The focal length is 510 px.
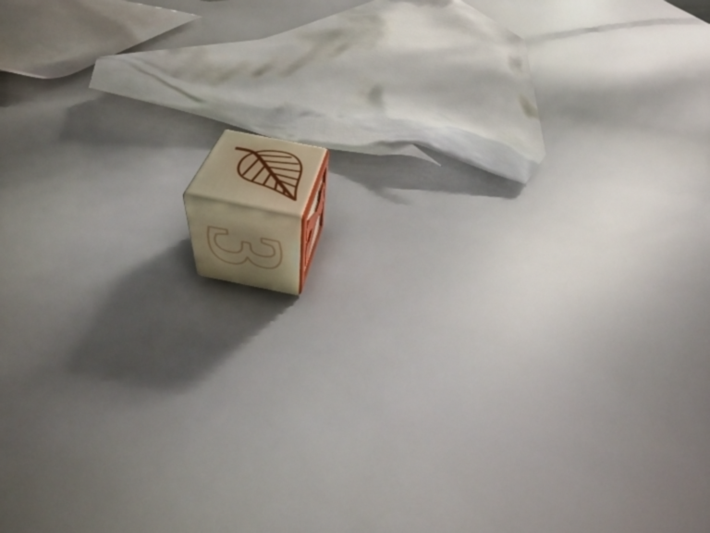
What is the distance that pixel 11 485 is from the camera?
0.345 ft

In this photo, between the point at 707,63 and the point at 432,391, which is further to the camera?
the point at 707,63

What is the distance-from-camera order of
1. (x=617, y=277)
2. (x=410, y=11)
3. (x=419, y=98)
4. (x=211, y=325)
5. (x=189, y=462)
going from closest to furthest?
1. (x=189, y=462)
2. (x=211, y=325)
3. (x=617, y=277)
4. (x=419, y=98)
5. (x=410, y=11)

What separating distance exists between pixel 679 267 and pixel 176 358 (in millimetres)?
159

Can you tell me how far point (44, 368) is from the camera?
0.403ft

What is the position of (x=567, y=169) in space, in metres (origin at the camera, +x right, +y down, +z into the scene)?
(0.083, -0.038, 0.201)

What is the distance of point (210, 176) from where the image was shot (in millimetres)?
129

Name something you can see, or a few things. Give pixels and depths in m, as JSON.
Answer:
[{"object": "crumpled white sheet", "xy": [348, 102], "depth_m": 0.209}, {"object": "cube", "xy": [255, 239], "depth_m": 0.130}]

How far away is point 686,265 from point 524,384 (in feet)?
0.269

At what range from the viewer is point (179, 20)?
0.810 feet

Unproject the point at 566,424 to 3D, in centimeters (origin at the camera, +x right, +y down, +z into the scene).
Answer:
(5.2, 3.9, 12.7)

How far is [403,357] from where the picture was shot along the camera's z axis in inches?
5.32

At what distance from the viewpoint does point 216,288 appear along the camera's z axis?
0.144 meters

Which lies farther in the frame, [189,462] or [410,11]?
[410,11]

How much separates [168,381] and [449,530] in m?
0.072

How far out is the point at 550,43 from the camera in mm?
281

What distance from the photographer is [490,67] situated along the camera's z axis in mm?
243
